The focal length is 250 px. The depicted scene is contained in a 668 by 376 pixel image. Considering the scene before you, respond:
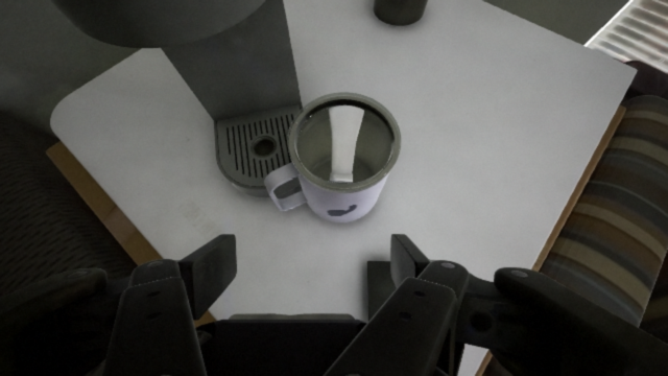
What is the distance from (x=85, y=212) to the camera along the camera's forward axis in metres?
0.380

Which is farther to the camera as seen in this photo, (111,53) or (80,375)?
(111,53)

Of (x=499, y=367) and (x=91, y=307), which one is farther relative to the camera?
(x=499, y=367)

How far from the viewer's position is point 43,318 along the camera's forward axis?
2.68 inches

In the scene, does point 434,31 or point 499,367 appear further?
point 434,31

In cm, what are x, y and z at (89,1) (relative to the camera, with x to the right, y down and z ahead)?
(-8.9, -6.8, 9.0)

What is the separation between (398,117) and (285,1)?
29.6 centimetres

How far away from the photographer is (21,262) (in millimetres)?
313

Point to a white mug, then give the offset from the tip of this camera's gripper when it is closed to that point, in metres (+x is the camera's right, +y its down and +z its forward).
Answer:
(318,195), offset (-0.003, -0.025, 0.073)

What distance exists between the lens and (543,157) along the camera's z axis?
0.994 feet

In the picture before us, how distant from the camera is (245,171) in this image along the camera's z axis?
0.268 metres

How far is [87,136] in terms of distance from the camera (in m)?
0.323

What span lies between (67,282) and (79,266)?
0.359 m

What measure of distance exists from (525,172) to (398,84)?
0.197 m

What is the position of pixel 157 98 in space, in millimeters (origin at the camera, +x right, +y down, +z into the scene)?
(-248, -125, 345)

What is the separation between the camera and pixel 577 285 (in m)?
0.294

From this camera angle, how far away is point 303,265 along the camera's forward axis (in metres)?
0.258

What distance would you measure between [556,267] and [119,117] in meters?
0.604
